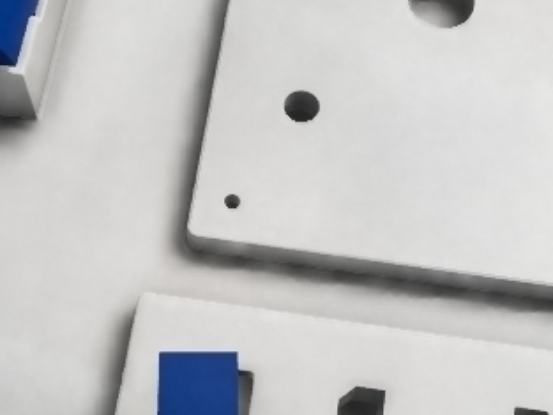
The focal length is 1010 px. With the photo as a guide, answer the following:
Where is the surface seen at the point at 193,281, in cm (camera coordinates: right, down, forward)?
(-2.0, 1.8, 24.4)

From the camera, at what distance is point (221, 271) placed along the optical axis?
0.246 m

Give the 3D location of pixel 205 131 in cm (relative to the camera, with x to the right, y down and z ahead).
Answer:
(-1.8, -1.9, 25.4)

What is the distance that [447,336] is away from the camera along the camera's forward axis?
0.234 meters

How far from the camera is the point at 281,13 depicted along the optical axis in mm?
271

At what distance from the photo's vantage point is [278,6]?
27.2cm

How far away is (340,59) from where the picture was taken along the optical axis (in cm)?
26.5

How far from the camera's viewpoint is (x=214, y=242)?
0.243 meters

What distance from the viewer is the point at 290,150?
25.3 centimetres

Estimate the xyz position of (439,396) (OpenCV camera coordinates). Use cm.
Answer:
(3.6, 4.2, 22.6)

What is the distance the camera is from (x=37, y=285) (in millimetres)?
241

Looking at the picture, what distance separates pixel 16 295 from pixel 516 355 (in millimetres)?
118

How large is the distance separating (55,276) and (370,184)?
80 millimetres

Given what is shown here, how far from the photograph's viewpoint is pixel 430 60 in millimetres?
266
